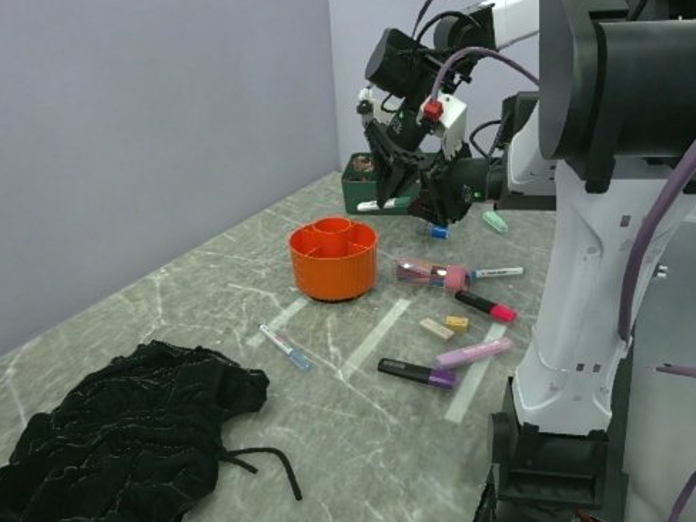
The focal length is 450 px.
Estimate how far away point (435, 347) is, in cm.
66.6
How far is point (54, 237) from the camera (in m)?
0.714
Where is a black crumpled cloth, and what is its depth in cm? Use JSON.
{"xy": [103, 442], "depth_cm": 46.7}
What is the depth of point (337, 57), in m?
1.215
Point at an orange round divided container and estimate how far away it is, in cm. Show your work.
Position in the image: (344, 246)
Edge pixels: (332, 217), (332, 303)
Size in pixels = 303 - 217 = 86 px
Physical size ≈ 14.9 cm
Depth = focal length · physical size / size in pixels = 450 · 14.9 / 86 = 78.0 cm
